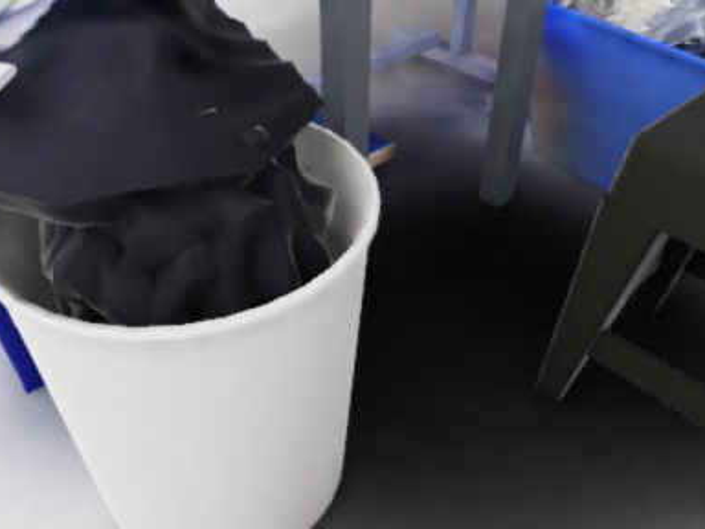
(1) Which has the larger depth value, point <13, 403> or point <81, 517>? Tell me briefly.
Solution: Farther: point <13, 403>
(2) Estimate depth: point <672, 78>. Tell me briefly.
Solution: Estimated at 51.5 inches.
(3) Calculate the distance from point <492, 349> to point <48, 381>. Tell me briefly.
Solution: ~28.6 inches
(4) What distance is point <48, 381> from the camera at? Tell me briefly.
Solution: Its depth is about 28.9 inches.
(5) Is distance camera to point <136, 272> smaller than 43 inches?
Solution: yes
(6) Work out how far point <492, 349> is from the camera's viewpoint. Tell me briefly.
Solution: Close to 47.8 inches.
